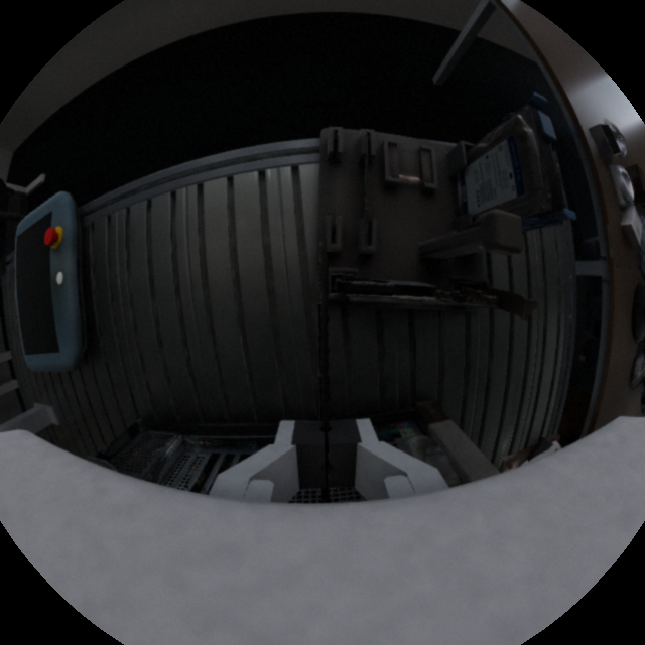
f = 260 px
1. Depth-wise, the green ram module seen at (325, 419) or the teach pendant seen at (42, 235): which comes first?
green ram module
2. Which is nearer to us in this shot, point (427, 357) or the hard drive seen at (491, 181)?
hard drive seen at (491, 181)
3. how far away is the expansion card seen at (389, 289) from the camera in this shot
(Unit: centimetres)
20.9
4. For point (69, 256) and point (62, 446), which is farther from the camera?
point (62, 446)
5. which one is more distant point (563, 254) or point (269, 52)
point (269, 52)
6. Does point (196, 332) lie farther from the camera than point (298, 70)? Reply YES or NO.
NO
